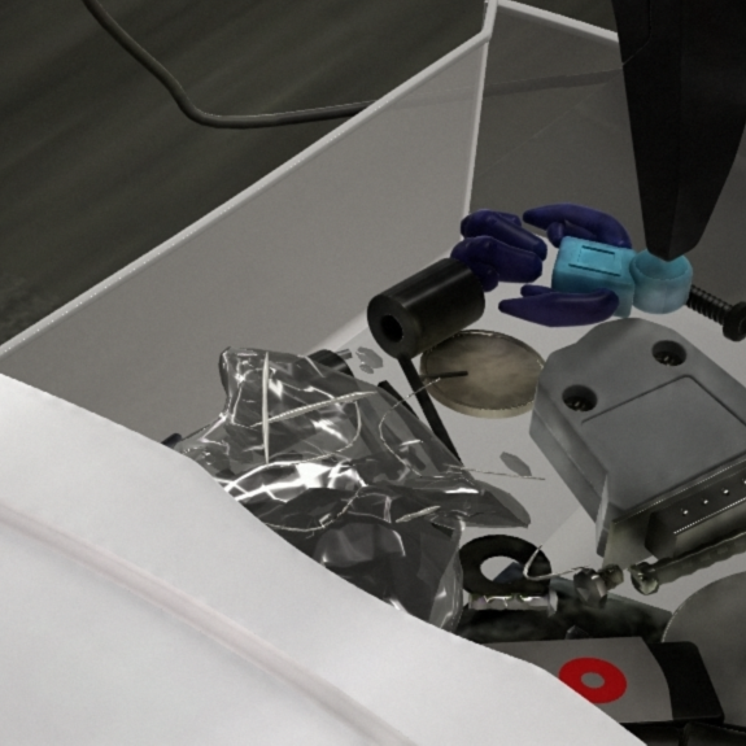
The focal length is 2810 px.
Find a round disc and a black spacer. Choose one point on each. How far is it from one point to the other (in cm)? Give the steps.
Round disc: pixel (500, 366), depth ≈ 46.7 cm
Black spacer: pixel (441, 301), depth ≈ 46.7 cm
Difference across the image ≈ 1.5 cm
Depth difference = 46.7 − 46.7 = 0.0 cm
Total distance = √(difference across the image² + depth difference²) = √(1.5² + 0.0²) = 1.5 cm
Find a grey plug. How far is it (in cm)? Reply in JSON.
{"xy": [668, 456], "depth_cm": 43.5}
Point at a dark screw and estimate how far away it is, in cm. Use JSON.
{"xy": [737, 314], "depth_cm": 47.6}
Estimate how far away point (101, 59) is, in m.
2.218
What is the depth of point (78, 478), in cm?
35.7
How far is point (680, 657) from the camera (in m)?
0.400
